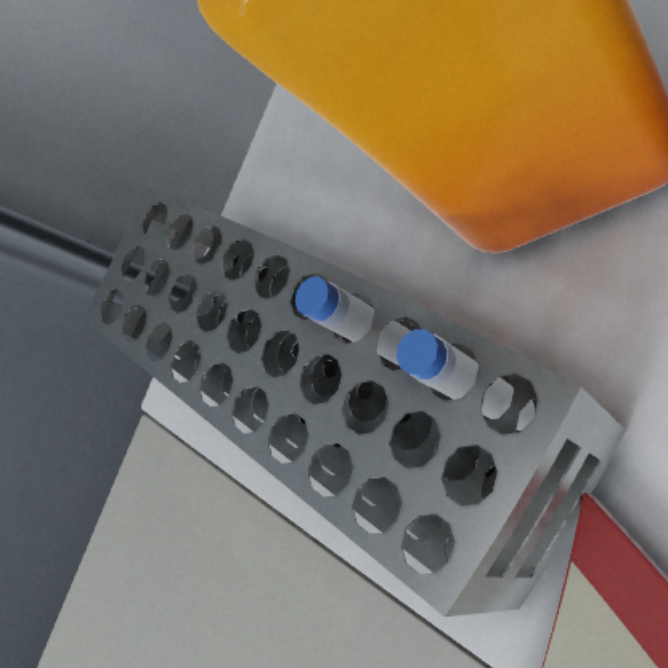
Camera-to-test tube rack located at x=487, y=533 range?
Options: 14.9in | 25.5in | 8.8in
-> 8.8in
Camera-to-spot at x=241, y=620 range?
Options: 30.8in | 14.4in
-> 14.4in
Camera-to-spot at x=370, y=119 range?
Options: 9.1in | 4.7in | 2.4in
-> 9.1in
Camera-to-spot at x=537, y=294 range?
Options: 4.1in | 8.7in | 6.0in | 12.7in
-> 12.7in
Camera-to-spot at x=350, y=235 range?
Options: 22.3in | 15.6in | 10.9in | 7.6in
-> 15.6in
Camera-to-spot at x=623, y=313 range?
Options: 7.5in | 11.6in | 17.9in | 4.9in
-> 11.6in
Which is nearest the camera out of the spot at x=190, y=537 and the spot at x=516, y=604?
Options: the spot at x=516, y=604 | the spot at x=190, y=537
-> the spot at x=516, y=604
